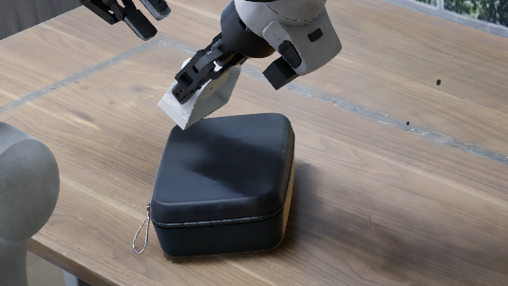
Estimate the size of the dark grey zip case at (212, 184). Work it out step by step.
Physical size ≈ 16.4 cm
Opposite edges: (154, 184), (293, 184)
Size in pixels = 293 − 154 = 139 px
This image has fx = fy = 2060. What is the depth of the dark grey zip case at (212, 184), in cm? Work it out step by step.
Distance = focal length × physical size / size in pixels = 2060 × 16.4 / 139 = 243.1 cm
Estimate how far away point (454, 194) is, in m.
2.425
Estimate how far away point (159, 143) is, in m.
2.686
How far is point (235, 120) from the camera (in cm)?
253.6
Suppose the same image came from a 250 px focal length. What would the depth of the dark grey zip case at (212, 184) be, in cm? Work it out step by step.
Distance = focal length × physical size / size in pixels = 250 × 16.4 / 139 = 29.5 cm
